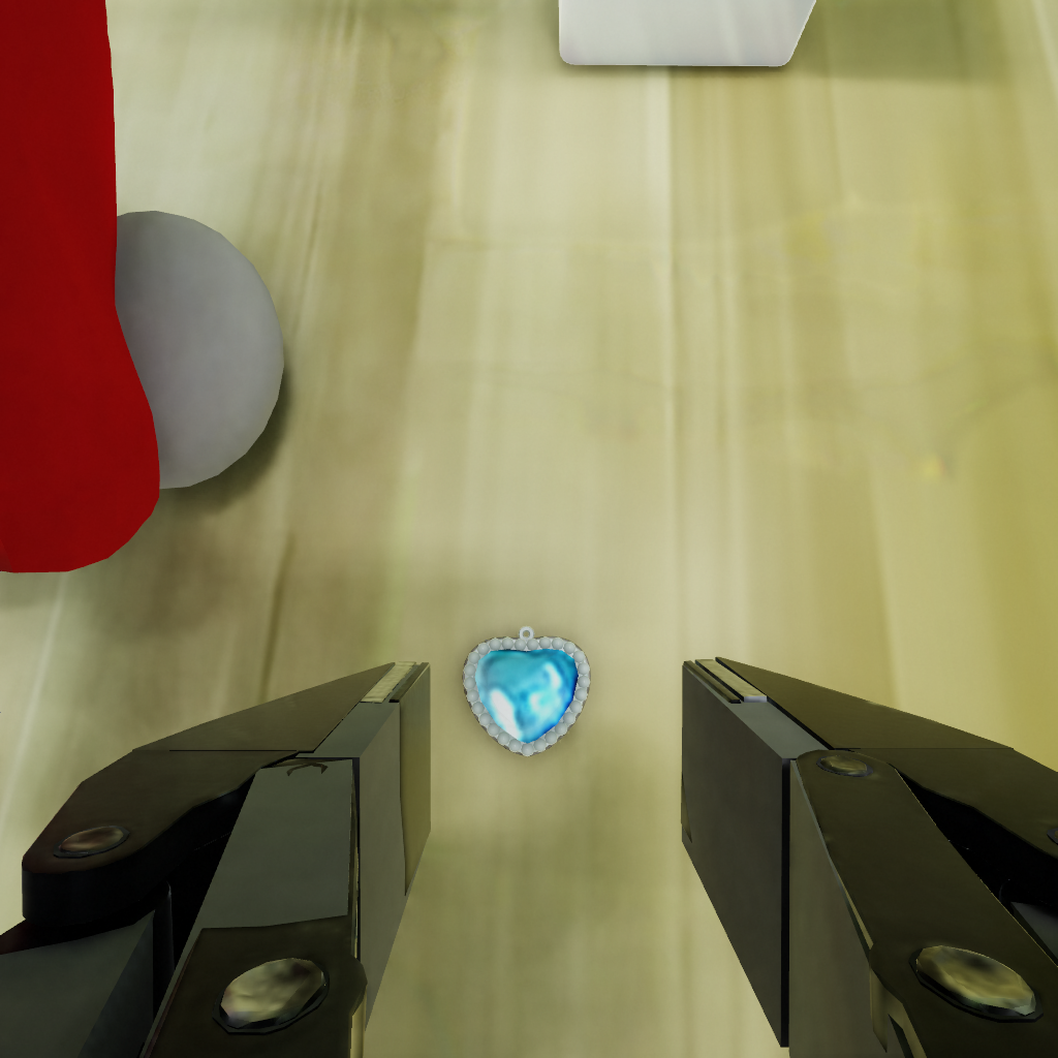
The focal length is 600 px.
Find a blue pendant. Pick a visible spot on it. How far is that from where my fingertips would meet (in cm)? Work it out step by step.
Where the fingertips would meet: pixel (553, 750), depth ≈ 9.2 cm
Blue pendant: pixel (515, 707), depth ≈ 15.1 cm
Forward = object depth − fingertip depth = 15.1 − 9.2 = 5.9 cm
Right of the fingertips ≈ -0.7 cm
Down from the fingertips ≈ 1.1 cm
Straight-line distance = √(forward² + right² + down²) = √(5.9² + (-0.7)² + 1.1²) = 6.0 cm
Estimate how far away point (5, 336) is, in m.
0.081
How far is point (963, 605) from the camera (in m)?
0.167
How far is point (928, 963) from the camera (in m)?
0.027
